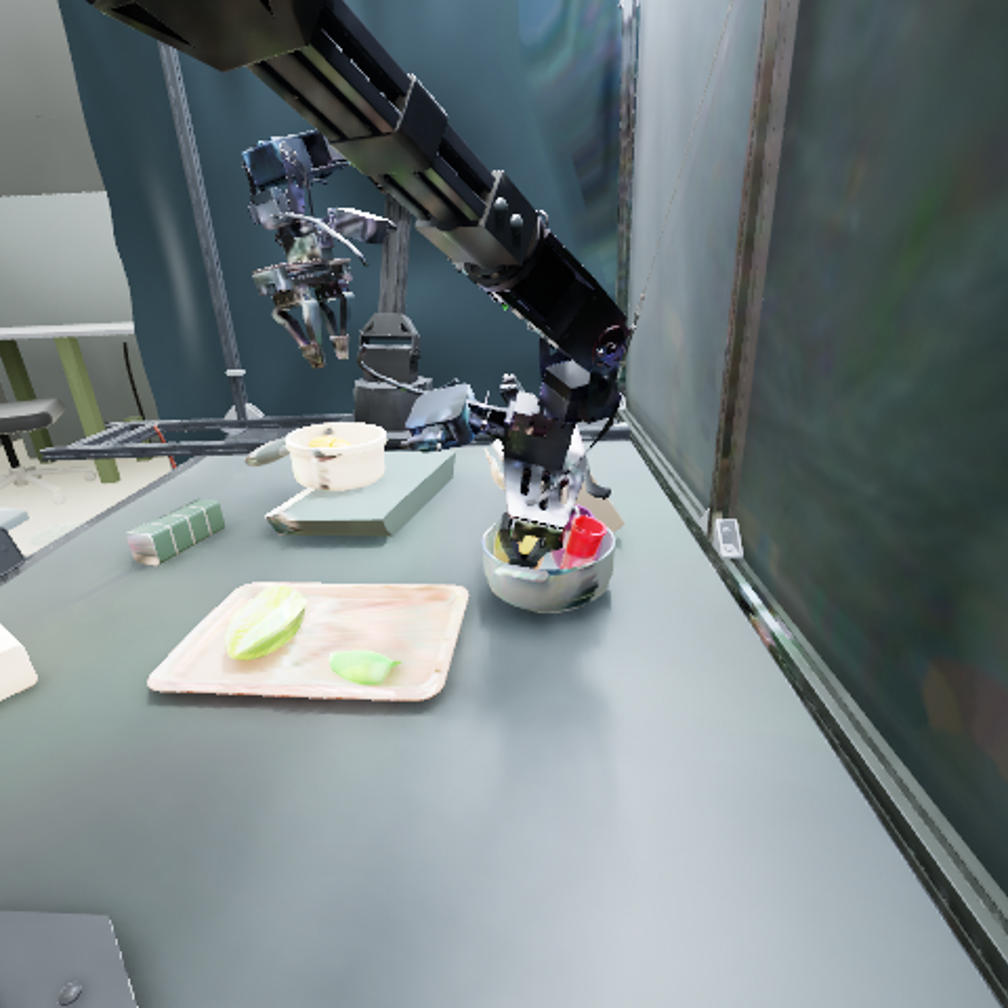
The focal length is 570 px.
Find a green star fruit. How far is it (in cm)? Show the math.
Position in the image: (271, 614)
Edge pixels: (228, 653), (302, 595)
Size in pixels = √((302 - 228)² + (653 - 595)²) = 94 px
Physical size ≈ 7.2 cm
Distance = focal length × physical size / size in pixels = 570 × 7.2 / 94 = 43.7 cm
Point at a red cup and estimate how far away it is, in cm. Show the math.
Position in the image: (578, 555)
Edge pixels: (579, 566), (591, 517)
Size in pixels = √((591 - 579)² + (566 - 517)²) = 50 px
Physical size ≈ 4.3 cm
Distance = focal length × physical size / size in pixels = 570 × 4.3 / 50 = 49.0 cm
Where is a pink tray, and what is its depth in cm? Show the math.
Position in the image: (334, 618)
Edge pixels: (189, 635), (455, 643)
Size in pixels = √((455 - 189)² + (643 - 635)²) = 266 px
Physical size ≈ 22.1 cm
Distance = focal length × physical size / size in pixels = 570 × 22.1 / 266 = 47.4 cm
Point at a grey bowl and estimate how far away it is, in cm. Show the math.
Position in the image: (544, 593)
Edge pixels: (483, 566), (612, 573)
Size in pixels = √((612 - 483)² + (573 - 566)²) = 129 px
Physical size ≈ 11.1 cm
Distance = focal length × physical size / size in pixels = 570 × 11.1 / 129 = 49.0 cm
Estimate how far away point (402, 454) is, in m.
0.83
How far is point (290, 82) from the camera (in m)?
0.20
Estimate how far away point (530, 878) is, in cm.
28.2
